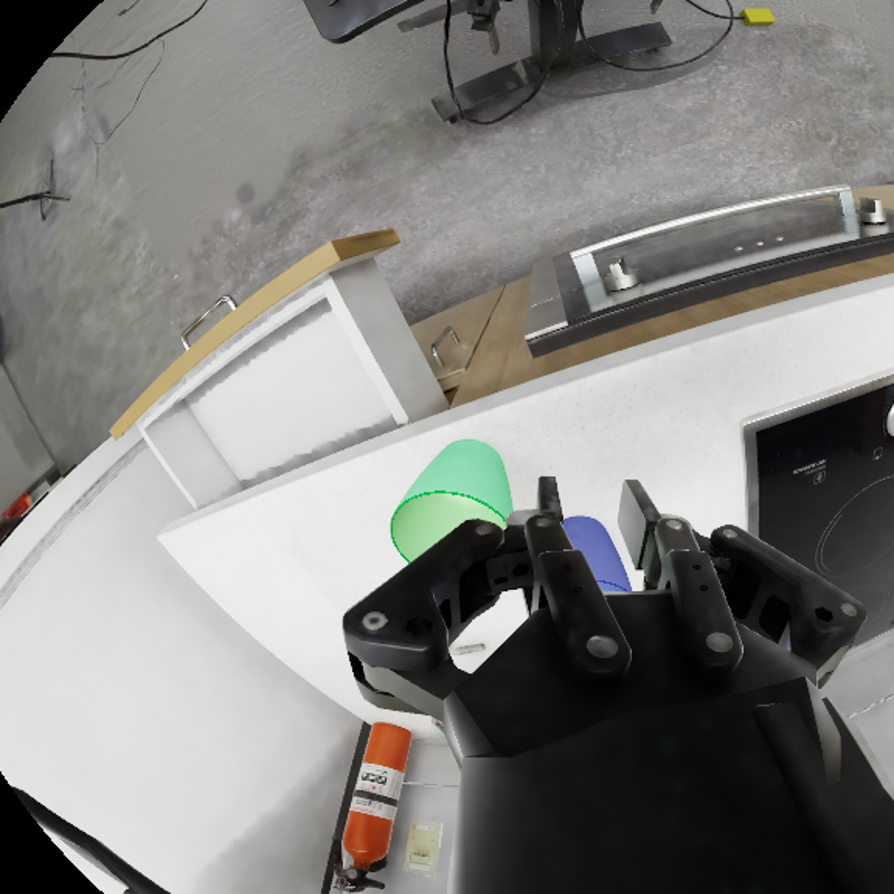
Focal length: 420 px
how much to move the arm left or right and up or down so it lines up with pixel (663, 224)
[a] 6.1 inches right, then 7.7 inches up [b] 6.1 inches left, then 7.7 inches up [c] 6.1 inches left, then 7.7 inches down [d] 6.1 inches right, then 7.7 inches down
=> a
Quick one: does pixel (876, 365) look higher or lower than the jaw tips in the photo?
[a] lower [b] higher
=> b
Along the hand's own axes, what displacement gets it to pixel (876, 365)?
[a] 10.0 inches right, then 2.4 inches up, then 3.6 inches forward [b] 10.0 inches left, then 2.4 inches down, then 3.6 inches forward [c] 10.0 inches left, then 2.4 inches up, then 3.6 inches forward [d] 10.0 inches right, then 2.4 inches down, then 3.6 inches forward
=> a
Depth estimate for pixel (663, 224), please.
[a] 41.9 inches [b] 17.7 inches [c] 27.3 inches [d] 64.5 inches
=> b
